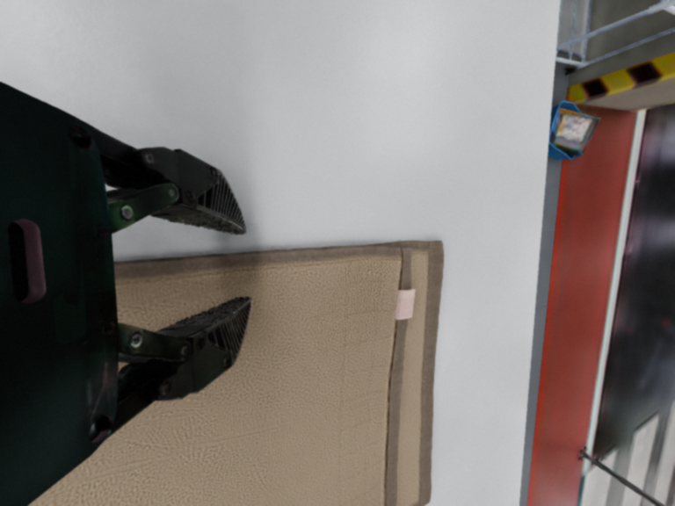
Is the rectangular container seen at [562, 143] further back in the scene than the spot at pixel [113, 72]? Write 1 for yes and 0 for no.

1

Is the spot at pixel [522, 230] more in the foreground than the rack seen at [577, 39]? Write 1 for yes and 0 for no.

1

I'd like the distance from the camera to the spot at pixel [440, 366].

~318 mm

The rectangular container seen at [562, 143] from the spot at pixel [400, 484], distance?

~1861 mm

The spot at pixel [400, 484] — depth?

~317 mm

does the spot at pixel [76, 344] exceed 90 mm in distance from the camera
Write 1 for yes and 0 for no.

0

What's the as-the-crow-flies distance from the spot at pixel [45, 128] to the rack seen at [577, 39]?

~1790 mm

